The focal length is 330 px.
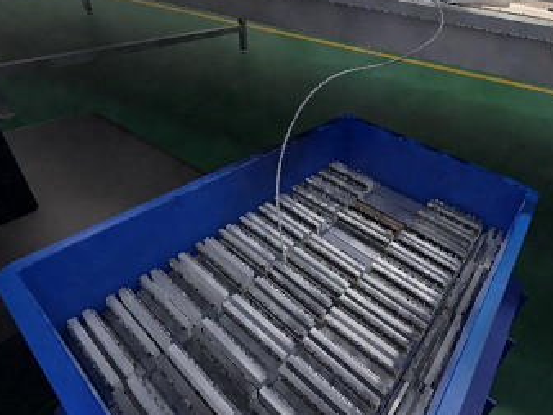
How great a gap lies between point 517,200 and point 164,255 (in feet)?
1.921

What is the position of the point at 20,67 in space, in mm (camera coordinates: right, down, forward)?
(-929, -568, 1466)

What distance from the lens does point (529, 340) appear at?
666 mm

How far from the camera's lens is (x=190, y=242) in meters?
0.568

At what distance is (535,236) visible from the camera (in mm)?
885

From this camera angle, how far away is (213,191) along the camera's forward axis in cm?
54.6

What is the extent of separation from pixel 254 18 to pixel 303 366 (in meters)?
0.579

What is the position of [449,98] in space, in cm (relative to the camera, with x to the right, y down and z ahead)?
(109.0, -68.6, 175.5)

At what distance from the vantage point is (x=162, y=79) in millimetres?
1903

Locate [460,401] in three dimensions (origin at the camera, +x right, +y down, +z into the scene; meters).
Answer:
(0.162, 0.162, 0.275)

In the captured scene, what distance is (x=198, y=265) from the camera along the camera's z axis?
544 mm

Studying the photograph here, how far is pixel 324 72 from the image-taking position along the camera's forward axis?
2077mm

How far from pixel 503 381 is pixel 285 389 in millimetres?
499

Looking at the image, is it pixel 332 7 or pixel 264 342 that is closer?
pixel 264 342

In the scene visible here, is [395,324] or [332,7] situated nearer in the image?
[395,324]

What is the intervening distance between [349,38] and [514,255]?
424mm

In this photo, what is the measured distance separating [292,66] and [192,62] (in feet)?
2.055

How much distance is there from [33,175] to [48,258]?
15.07 inches

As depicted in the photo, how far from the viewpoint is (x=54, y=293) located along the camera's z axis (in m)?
0.464

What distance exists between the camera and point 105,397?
17.58 inches
